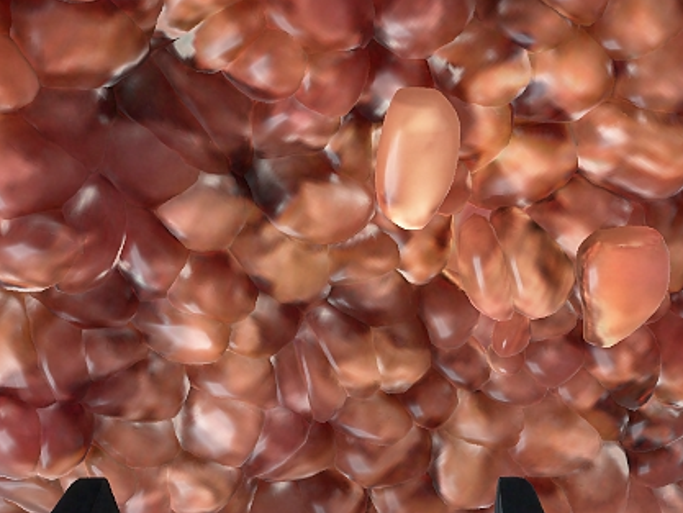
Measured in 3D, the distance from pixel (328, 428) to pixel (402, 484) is 2.5 cm.
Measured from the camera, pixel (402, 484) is 28.7 cm away.
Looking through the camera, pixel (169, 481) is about 27.6 cm away.
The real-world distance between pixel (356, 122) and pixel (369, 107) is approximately 0.5 cm.
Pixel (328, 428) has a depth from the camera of 28.6 cm.
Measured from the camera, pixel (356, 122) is 25.8 cm away.
